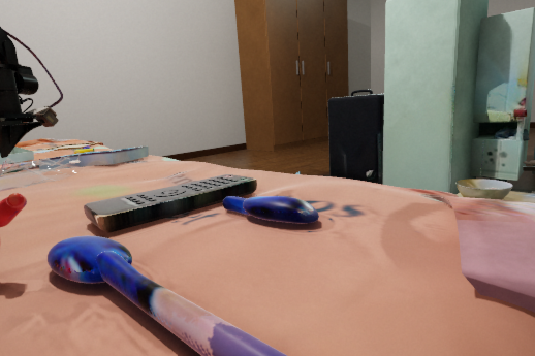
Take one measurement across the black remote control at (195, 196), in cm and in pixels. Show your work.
Actual size: about 16.5 cm
Opposite edges: (89, 219), (256, 184)
Apparent size = sqrt((256 - 89)^2 + (219 - 184)^2) = 171 px
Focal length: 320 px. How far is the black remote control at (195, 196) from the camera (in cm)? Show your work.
Depth = focal length * actual size / apparent size = 320 * 16.5 / 171 = 30.9 cm
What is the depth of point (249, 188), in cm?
35.0
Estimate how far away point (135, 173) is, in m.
0.567
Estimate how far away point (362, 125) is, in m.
1.953
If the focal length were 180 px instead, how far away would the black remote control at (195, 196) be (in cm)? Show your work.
Depth = focal length * actual size / apparent size = 180 * 16.5 / 171 = 17.4 cm
